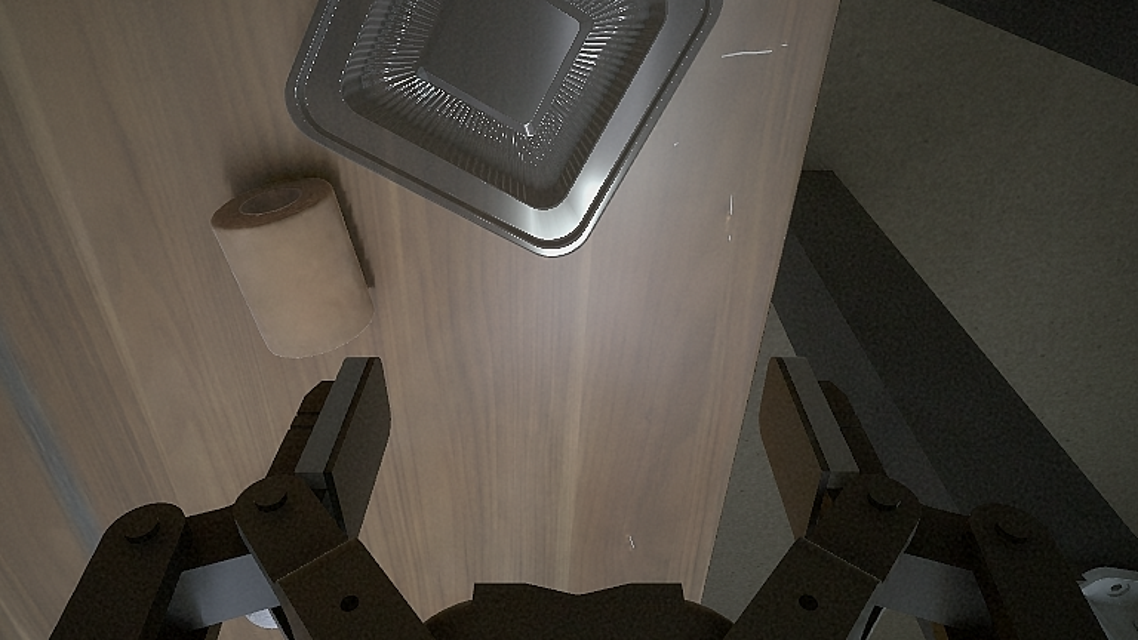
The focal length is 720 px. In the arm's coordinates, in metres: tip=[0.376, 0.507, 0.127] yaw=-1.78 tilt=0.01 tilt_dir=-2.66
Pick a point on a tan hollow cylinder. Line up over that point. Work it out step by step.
Tan hollow cylinder: pixel (285, 273)
Spot straight below the gripper: (569, 99)
Offset right in the image ≈ -0.137 m
Offset up in the image ≈ -0.069 m
Image right, in the arm's axes = (cos(yaw), sin(yaw)) = (cos(-1.78), sin(-1.78)) = (-0.208, -0.978)
Image up, in the arm's axes = (-sin(yaw), cos(yaw)) = (0.978, -0.208)
Move = offset right · image right + offset up · image up = -0.137 · (-0.208, -0.978) + (-0.069) · (0.978, -0.208) = (-0.039, 0.148) m
New position = tip + move = (0.376, 0.507) + (-0.039, 0.148) = (0.337, 0.655) m
Length of the move = √((-0.039)² + 0.148²) = 0.153 m
Lined up before the move (within 0.02 m)? 0.153 ≥ 0.02, so no
